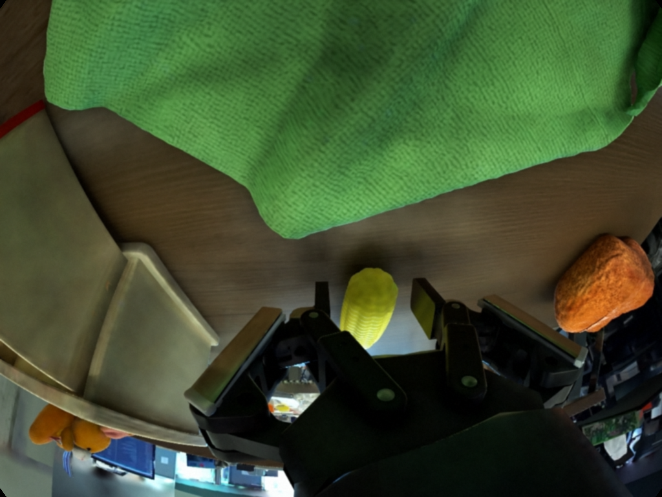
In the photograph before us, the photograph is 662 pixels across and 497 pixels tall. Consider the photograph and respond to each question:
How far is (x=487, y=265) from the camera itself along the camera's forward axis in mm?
176

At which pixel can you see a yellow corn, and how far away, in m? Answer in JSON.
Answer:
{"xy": [368, 319], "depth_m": 0.157}

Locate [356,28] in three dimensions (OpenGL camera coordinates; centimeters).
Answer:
(0.8, 6.6, -6.6)

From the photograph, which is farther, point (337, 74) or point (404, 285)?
point (404, 285)

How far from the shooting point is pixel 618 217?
0.446 ft

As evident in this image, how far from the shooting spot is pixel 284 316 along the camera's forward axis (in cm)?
11.6

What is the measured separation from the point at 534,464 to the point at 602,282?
0.208m

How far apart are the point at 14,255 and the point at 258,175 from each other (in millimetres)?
117

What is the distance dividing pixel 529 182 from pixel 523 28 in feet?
0.266

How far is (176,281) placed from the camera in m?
0.182

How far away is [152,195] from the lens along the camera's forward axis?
12.2 centimetres

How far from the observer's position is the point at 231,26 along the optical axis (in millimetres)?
67

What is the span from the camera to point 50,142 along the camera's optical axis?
3.15 inches

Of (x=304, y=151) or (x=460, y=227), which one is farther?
(x=460, y=227)

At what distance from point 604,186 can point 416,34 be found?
160mm

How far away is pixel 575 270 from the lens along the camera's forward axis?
0.171m

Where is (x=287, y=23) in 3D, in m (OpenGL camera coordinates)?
(-0.014, 0.071, -0.069)

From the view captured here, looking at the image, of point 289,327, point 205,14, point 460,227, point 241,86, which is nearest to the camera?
point 205,14
